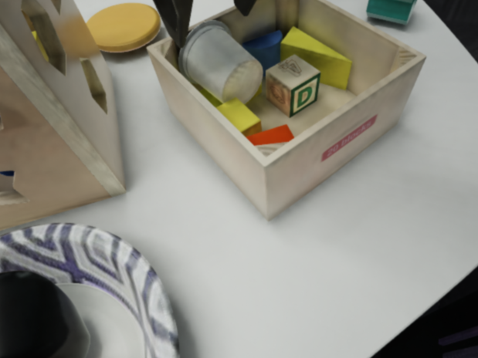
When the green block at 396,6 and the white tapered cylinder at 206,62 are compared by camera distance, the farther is the green block.
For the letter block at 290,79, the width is 1.8in.
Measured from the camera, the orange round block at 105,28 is 12.5in away.
